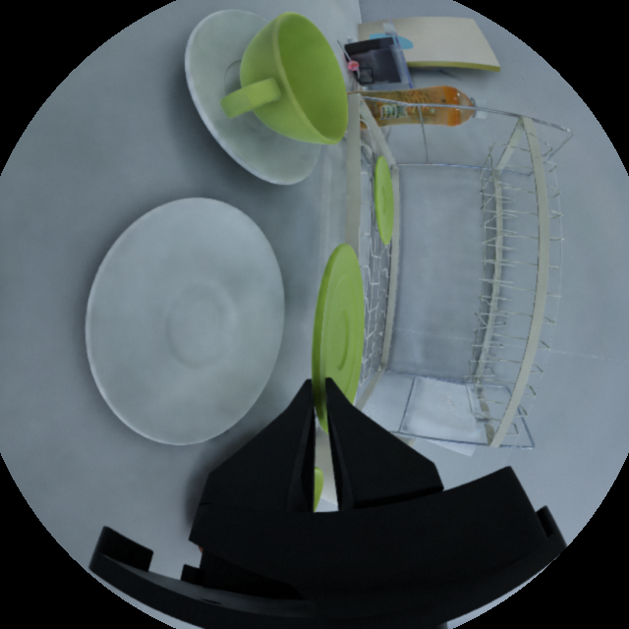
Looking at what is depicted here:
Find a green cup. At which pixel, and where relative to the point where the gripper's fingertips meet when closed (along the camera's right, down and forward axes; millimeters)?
(295, 86), offset (-19, -229, 19)

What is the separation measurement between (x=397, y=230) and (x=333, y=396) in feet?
1.290

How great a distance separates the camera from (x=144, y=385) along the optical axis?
0.089 metres

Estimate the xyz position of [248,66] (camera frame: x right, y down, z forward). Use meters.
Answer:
(-0.037, -0.139, 0.076)

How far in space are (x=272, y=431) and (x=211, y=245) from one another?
0.337ft

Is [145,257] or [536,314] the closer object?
[145,257]

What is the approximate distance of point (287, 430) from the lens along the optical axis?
0.202 ft

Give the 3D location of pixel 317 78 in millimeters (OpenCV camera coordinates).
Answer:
(3, -202, 130)

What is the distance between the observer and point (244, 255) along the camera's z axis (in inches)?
5.59

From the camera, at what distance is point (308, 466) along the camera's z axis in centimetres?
8.4

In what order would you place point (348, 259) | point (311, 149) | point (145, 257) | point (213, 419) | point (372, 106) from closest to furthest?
point (145, 257) → point (213, 419) → point (348, 259) → point (311, 149) → point (372, 106)

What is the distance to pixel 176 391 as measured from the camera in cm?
10.8

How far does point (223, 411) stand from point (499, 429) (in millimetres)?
296

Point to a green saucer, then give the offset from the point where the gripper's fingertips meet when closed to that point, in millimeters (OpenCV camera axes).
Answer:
[340, 270], offset (13, -62, 24)

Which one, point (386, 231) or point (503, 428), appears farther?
point (386, 231)

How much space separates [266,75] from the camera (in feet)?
0.249

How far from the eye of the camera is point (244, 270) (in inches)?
5.76

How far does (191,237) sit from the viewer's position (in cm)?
10.5

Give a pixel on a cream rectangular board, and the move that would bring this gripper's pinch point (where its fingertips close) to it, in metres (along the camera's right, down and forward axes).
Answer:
[414, 65], offset (0.222, -0.598, 0.168)

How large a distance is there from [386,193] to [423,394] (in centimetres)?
31.2
